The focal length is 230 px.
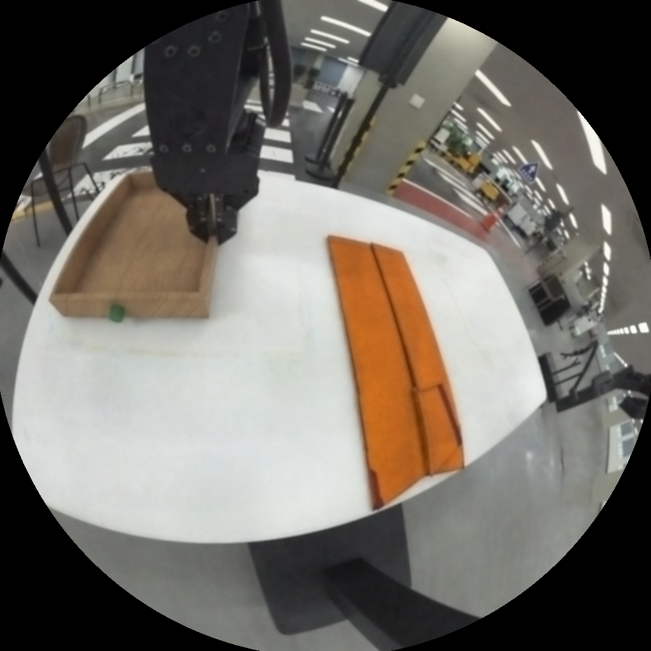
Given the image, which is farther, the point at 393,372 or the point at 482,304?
the point at 482,304

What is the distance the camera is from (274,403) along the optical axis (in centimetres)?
22.3

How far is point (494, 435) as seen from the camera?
0.312 meters

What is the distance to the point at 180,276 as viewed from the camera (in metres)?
0.232

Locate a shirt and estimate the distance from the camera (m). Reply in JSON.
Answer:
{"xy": [394, 368], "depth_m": 0.285}

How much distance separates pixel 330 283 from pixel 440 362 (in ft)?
0.684

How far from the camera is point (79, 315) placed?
0.512ft

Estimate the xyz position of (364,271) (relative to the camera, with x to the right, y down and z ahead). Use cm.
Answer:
(6.1, -8.5, 34.9)

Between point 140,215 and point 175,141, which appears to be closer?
point 175,141

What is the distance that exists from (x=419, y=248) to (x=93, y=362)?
0.608 metres

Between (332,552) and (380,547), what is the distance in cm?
18.9

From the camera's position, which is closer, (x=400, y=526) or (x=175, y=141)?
(x=175, y=141)

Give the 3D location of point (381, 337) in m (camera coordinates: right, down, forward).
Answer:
(0.075, 0.016, 0.301)

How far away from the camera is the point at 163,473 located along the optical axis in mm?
146

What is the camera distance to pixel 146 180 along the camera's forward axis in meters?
0.260

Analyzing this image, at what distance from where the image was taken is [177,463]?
158 mm

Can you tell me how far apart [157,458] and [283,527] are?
14.0 cm

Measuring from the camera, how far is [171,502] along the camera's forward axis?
0.135 meters
